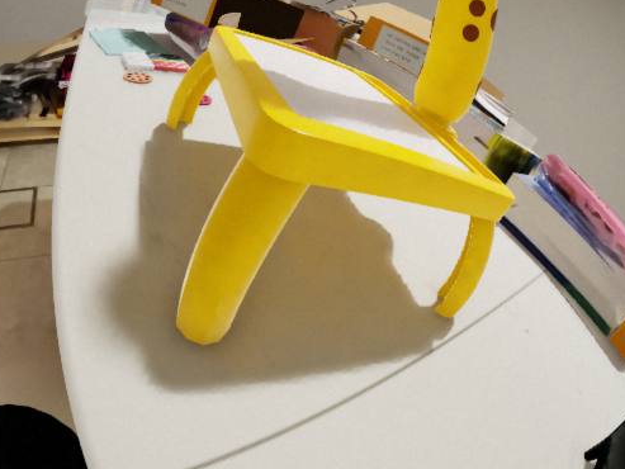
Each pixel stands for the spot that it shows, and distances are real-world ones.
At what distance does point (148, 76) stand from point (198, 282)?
0.310 m

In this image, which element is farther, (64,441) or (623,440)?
(64,441)

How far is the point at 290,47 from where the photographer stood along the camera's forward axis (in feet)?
0.775

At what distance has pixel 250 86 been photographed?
0.116 m

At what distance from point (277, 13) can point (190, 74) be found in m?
0.314

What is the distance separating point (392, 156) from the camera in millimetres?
117

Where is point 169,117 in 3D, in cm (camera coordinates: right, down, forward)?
(-11.6, -9.6, 25.2)

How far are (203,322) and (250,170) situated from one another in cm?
6.0

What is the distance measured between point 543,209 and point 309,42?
0.501 metres

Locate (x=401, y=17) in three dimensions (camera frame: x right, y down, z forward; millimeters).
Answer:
(218, -557, 732)

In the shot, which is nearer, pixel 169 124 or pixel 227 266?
pixel 227 266

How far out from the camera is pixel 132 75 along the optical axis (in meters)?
0.307

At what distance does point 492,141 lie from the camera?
38.4 centimetres

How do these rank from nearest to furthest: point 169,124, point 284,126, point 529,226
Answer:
point 284,126
point 169,124
point 529,226

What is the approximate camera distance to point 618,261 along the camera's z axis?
297mm

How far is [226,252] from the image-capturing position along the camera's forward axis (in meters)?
0.111

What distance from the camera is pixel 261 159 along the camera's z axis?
0.104m
